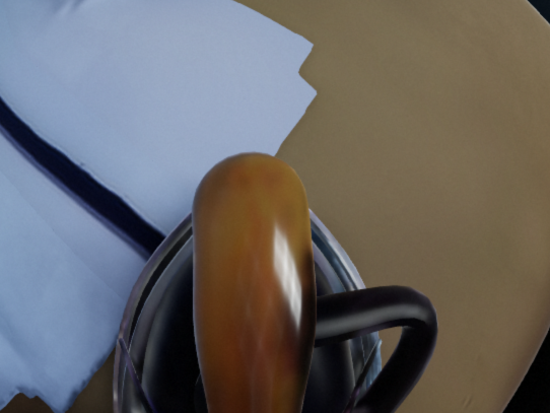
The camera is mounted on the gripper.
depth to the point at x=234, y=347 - 7.2 cm.
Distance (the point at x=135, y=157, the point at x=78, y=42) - 11.6 cm.
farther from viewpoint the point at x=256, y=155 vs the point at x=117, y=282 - The point at x=117, y=282.
